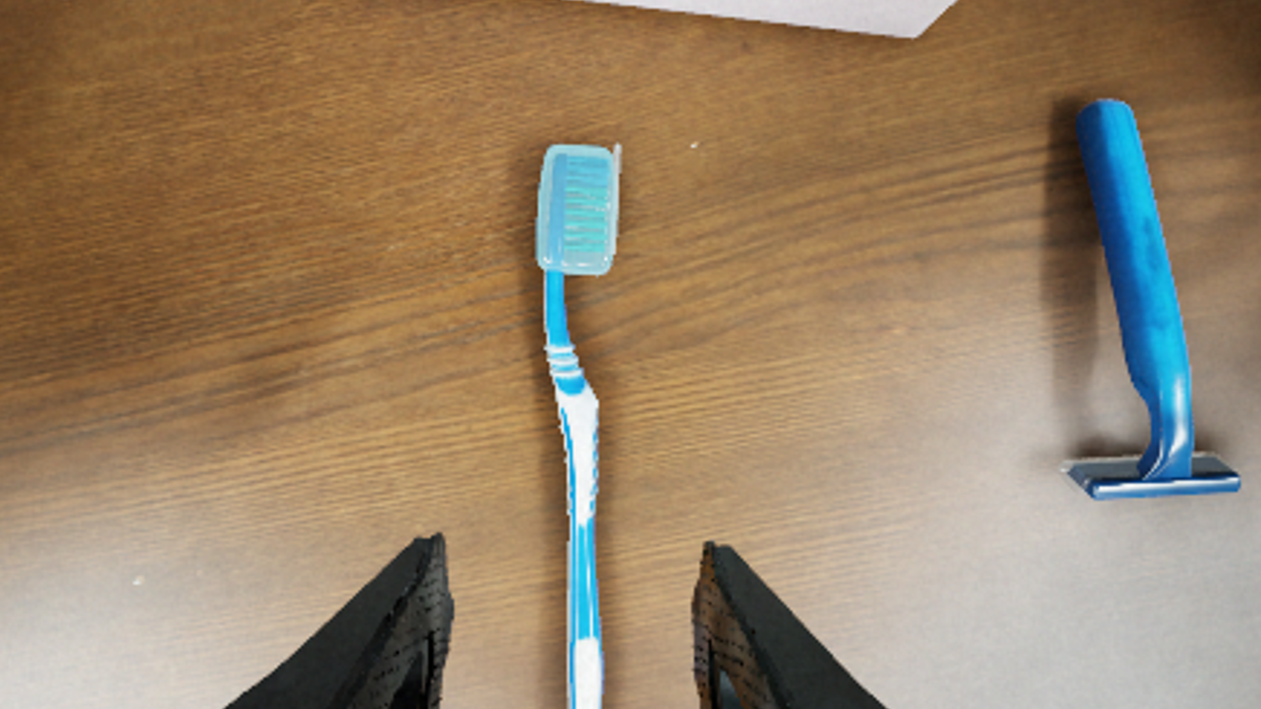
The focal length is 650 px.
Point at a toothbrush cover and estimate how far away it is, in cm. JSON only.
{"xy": [579, 244], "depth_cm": 18.0}
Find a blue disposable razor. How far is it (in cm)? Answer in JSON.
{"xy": [1138, 331], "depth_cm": 17.6}
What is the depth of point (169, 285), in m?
0.198
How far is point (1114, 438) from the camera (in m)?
0.190
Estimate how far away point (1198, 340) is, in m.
0.191
